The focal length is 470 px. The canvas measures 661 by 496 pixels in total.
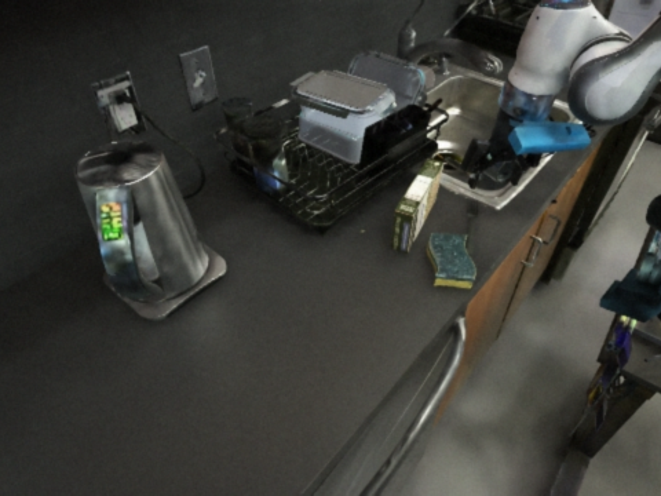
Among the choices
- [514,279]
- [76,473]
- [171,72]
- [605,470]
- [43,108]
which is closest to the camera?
[76,473]

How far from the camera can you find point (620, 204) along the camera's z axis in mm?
2277

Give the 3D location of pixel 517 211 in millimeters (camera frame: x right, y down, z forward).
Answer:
(384, -75, 940)

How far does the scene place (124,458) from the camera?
2.025ft

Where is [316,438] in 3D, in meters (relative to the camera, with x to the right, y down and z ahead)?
(-0.018, 0.252, 0.623)

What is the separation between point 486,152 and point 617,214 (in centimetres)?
176.9

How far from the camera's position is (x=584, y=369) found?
163.0 cm

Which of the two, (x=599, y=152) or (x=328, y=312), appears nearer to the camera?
(x=328, y=312)

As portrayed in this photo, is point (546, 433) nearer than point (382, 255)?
No

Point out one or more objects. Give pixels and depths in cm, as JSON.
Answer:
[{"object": "tap spout", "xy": [477, 58], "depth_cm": 103.2}, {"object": "steel kettle", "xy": [145, 185], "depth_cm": 65.2}]

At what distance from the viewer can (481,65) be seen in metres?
1.024

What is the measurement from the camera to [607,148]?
4.663 ft

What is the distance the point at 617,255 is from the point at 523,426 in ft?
3.309

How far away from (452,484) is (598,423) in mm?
754

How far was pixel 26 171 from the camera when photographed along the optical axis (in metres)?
0.770

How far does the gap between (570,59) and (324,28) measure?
61.5 cm

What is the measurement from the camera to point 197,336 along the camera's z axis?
74.6 cm

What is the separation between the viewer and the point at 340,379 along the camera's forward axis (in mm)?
684
